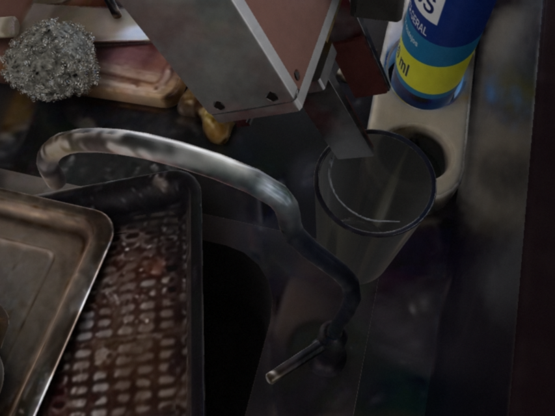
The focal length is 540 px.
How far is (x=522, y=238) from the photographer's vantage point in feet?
0.807

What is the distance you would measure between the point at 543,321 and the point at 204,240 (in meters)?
0.270

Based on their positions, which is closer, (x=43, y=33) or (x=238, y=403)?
(x=43, y=33)

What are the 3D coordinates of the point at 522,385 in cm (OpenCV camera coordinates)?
(9.6, 6.9, 21.5)

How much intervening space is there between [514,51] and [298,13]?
0.200m

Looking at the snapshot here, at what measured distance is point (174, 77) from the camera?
492 mm

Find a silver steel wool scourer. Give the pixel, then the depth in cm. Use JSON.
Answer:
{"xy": [70, 60], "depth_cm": 45.7}

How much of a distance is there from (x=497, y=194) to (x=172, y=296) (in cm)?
23.1

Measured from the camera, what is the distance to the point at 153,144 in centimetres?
17.4

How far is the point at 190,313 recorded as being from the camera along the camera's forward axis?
370 mm

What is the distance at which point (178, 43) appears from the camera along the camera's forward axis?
204mm

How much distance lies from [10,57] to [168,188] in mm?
187

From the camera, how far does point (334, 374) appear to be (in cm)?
38.0

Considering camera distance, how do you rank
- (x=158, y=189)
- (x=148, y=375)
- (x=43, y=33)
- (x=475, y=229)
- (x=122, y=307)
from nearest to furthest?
(x=475, y=229), (x=148, y=375), (x=122, y=307), (x=158, y=189), (x=43, y=33)

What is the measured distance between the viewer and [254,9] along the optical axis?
191 millimetres

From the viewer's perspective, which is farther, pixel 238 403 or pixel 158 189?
pixel 238 403

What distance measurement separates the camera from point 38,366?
1.232ft

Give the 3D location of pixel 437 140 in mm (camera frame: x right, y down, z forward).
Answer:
(130, -55, 446)
